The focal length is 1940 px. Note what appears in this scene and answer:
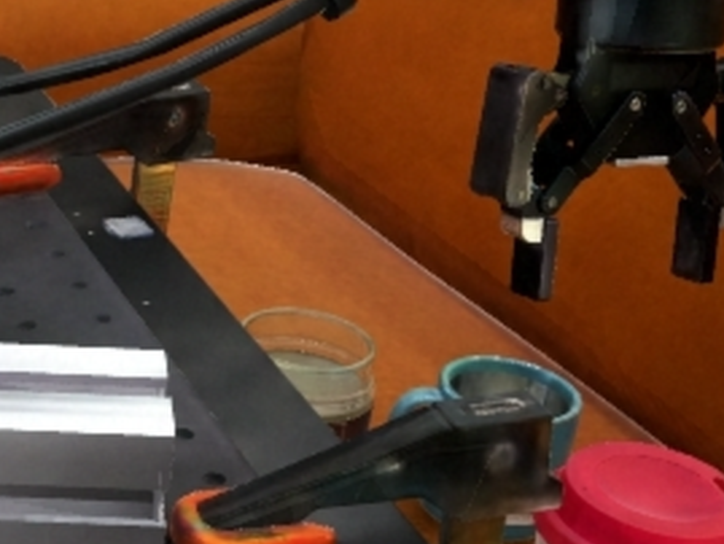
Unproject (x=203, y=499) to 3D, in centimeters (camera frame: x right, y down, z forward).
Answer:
(-4.2, 6.0, 51.4)

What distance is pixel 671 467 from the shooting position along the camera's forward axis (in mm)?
879

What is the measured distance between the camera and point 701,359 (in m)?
1.30

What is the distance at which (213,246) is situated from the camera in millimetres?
1470

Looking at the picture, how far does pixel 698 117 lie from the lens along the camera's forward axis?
0.89m

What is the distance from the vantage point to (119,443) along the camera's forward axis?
1.559ft

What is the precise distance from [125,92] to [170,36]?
19 mm

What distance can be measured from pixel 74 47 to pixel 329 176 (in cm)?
24.7

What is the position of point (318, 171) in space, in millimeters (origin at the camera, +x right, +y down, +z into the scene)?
(-38, -87, 1689)

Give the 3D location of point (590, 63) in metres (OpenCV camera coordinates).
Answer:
(0.098, -0.091, 0.861)

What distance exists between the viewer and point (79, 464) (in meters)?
0.48

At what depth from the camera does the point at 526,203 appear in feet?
2.83

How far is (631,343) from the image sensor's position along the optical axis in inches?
53.08

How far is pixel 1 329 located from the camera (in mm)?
610
